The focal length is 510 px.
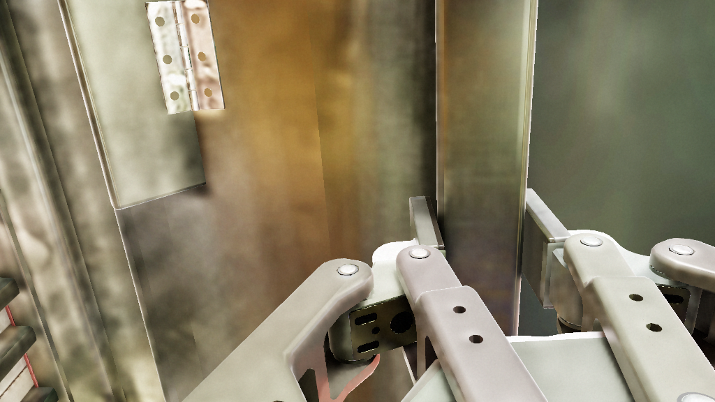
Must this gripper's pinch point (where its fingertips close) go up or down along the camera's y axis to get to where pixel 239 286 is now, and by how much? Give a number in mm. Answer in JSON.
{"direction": "down", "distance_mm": 33}

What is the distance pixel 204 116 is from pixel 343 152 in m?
0.06

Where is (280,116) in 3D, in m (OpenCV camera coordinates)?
(-0.031, -0.033, 0.204)

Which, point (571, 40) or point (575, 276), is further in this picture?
point (571, 40)

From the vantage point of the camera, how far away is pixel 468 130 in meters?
0.14

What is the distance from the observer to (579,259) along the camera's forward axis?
0.385 ft

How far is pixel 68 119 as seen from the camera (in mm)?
241

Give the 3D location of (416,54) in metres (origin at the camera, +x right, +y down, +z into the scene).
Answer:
(0.019, -0.048, 0.169)

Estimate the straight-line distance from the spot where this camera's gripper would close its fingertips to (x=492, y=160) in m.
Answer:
0.04

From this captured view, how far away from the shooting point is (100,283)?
0.27m

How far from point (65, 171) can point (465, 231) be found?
20.3 cm

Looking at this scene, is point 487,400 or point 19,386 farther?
point 19,386

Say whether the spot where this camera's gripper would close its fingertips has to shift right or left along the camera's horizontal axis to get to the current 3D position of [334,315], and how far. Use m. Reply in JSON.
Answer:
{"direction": "left", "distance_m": 0.042}

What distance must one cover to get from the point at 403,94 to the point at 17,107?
0.18 m

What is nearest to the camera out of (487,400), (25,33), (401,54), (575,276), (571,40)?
(487,400)

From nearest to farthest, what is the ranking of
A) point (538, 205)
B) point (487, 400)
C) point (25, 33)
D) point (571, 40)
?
point (487, 400) < point (538, 205) < point (25, 33) < point (571, 40)

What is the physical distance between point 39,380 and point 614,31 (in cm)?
43.3

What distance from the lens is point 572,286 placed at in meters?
0.12

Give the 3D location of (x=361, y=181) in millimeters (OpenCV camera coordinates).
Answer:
(2, -8, 204)

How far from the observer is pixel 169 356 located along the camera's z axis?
0.27m

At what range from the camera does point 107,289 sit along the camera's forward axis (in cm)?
27.6

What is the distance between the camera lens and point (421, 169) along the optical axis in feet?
0.60

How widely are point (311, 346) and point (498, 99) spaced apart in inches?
3.06

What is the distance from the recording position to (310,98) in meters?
0.20

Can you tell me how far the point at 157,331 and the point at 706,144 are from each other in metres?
0.42

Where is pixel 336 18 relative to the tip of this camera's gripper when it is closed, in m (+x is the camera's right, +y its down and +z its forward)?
(-0.045, -0.072, 0.012)
